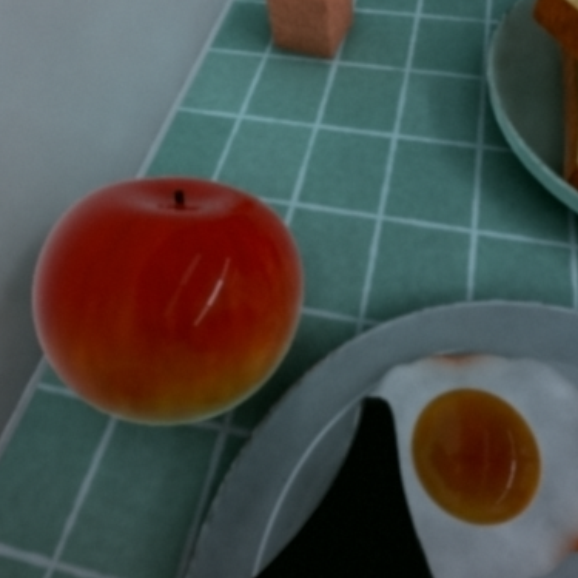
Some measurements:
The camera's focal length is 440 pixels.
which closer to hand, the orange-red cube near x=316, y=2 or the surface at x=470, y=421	surface at x=470, y=421
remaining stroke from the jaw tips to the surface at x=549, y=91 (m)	0.133
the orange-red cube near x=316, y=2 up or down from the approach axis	up
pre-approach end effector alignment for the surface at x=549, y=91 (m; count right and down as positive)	0.063, -0.094
